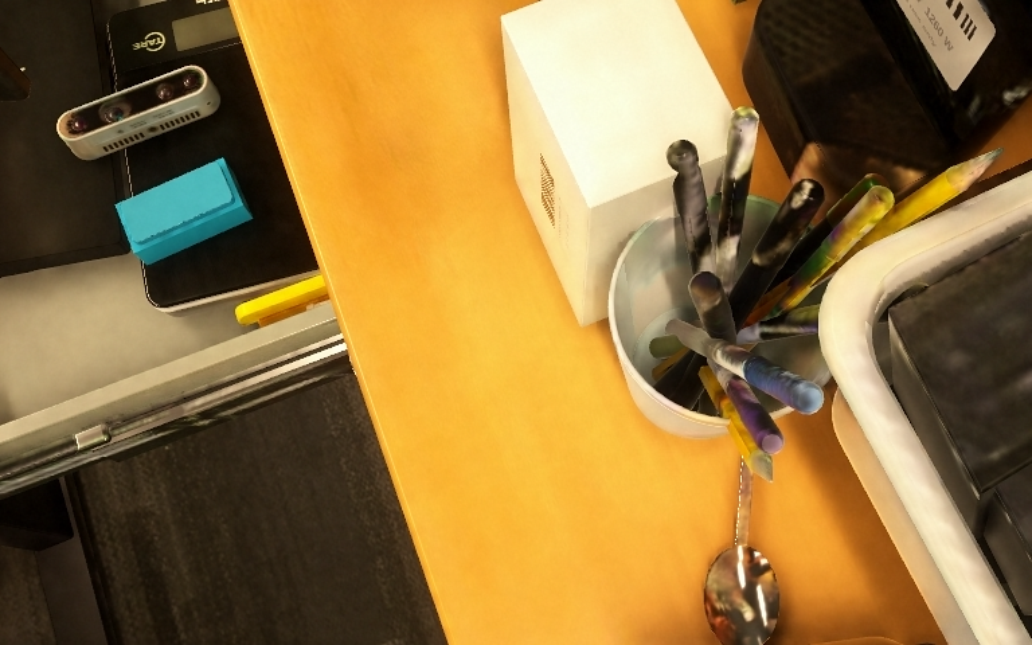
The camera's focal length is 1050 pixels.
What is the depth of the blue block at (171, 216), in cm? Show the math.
True size ≈ 6.5 cm
Endpoints: (127, 236), (240, 187)
Size in pixels = sqrt((240 - 127)^2 + (236 - 187)^2) = 123 px
Depth = focal length * true size / size in pixels = 1050 * 6.5 / 123 = 55.5 cm
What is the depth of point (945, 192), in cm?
27.8
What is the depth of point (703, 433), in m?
0.374
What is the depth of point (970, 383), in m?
0.271
